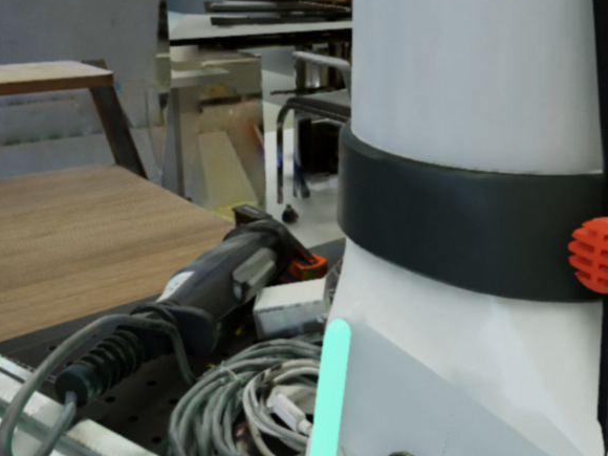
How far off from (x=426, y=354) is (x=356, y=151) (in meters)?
0.07

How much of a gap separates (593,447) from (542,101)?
0.317 ft

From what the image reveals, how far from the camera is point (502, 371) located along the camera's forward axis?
209 millimetres

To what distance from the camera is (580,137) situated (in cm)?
20.4

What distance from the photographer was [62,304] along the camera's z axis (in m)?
0.67

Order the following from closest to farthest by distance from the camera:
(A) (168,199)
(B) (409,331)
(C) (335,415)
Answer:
(B) (409,331) < (C) (335,415) < (A) (168,199)

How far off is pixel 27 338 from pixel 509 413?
408mm

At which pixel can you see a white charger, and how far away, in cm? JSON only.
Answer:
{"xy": [285, 303], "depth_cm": 48.7}

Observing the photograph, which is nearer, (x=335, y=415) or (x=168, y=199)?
(x=335, y=415)

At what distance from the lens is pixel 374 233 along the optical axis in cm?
23.6

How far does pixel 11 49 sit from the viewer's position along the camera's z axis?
1548mm

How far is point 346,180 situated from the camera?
0.25m

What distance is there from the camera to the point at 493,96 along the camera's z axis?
0.20 meters

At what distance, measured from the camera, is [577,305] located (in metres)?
0.21

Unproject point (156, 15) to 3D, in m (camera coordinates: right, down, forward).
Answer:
(-0.316, -0.469, 1.705)

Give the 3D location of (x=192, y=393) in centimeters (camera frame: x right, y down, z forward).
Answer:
(-5.8, 8.9, 40.8)

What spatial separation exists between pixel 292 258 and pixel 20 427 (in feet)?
0.89
